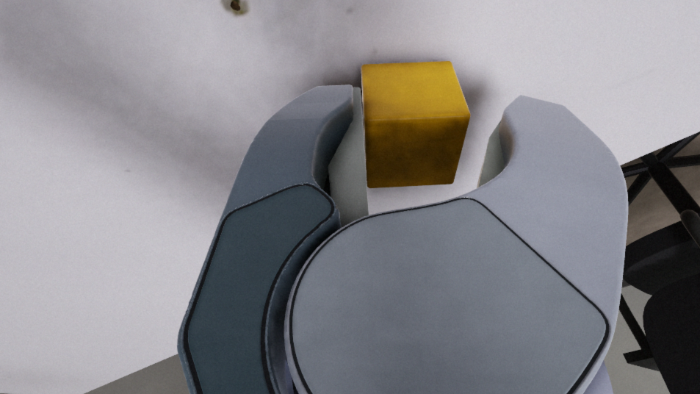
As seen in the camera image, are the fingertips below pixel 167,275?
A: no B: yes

A

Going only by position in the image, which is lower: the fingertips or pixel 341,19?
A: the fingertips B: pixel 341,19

A

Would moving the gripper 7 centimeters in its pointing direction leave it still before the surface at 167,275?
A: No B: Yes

A

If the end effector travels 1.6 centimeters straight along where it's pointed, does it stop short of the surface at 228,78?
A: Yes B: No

A

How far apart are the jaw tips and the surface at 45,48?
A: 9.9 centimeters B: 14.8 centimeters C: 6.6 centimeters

B

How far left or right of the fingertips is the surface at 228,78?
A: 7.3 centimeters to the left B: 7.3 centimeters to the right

A

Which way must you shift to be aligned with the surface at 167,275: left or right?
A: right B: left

B

